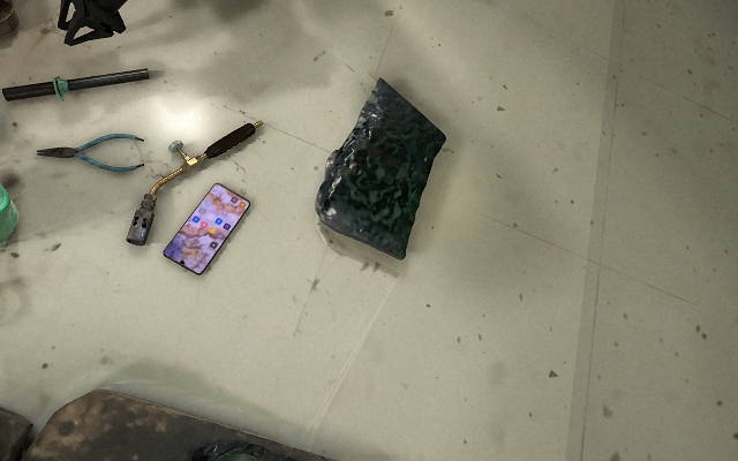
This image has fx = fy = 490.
Query: Need depth of the blue handled pliers seen at (53, 151) from the camera.
Result: roughly 840 millimetres
Query: Need depth of the mobile phone seen at (218, 209) from the camera.
Result: roughly 884 millimetres
Query: Need depth of the spot at pixel (728, 74) from the camera.
Result: roughly 1478 millimetres
Query: Need depth of the black tube seen at (87, 83) from the camera.
Result: roughly 885 millimetres
Query: Need depth of the gas blowtorch seen at (143, 232) from the camera.
Result: roughly 816 millimetres
